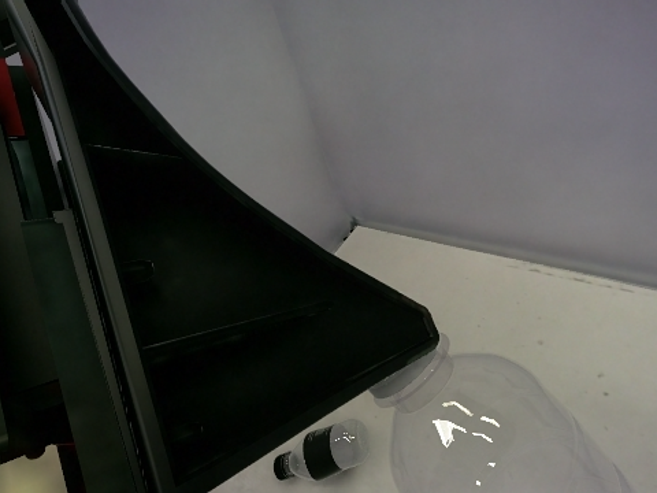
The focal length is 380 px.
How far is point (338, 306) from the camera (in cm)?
10.4
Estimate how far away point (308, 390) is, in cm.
9.1
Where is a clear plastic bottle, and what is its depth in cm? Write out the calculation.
Pixel: (329, 458)
Edge pixels: (282, 470), (367, 434)
Size in pixels = √((367 - 282)² + (470 - 434)²) = 92 px
Actual size ≈ 12.7 cm
Distance = focal length · actual size / size in pixels = 380 · 12.7 / 92 = 52.5 cm
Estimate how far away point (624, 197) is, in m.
0.569
